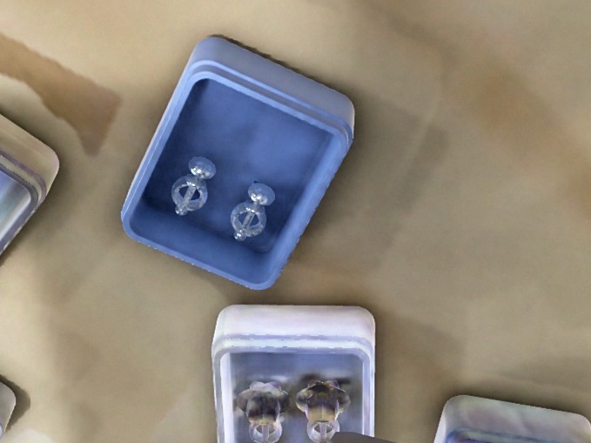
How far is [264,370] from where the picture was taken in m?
0.17

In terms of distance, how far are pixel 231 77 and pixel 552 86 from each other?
1.51 inches

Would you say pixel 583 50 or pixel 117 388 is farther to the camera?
pixel 117 388

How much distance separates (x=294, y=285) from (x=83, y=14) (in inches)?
1.73

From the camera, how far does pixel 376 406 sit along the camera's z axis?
18.0cm

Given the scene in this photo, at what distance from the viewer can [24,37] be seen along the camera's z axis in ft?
0.51

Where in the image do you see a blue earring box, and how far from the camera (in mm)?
[191, 181], 157 mm

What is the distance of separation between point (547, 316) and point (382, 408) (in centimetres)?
2.6

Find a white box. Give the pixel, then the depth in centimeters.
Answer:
(268, 369), 17.5 centimeters

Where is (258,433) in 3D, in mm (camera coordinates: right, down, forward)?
(-5, 28, 176)

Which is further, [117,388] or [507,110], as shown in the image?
[117,388]

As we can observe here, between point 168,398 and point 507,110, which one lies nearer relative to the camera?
point 507,110

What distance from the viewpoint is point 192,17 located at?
15.4 cm

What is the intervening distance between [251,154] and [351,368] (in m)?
0.03

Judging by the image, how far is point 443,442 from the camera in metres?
0.17

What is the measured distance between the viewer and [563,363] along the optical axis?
0.17 meters

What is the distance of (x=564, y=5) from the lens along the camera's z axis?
0.492ft

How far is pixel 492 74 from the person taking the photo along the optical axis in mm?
155

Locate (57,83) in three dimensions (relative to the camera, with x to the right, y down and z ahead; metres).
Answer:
(-0.028, -0.016, 0.159)
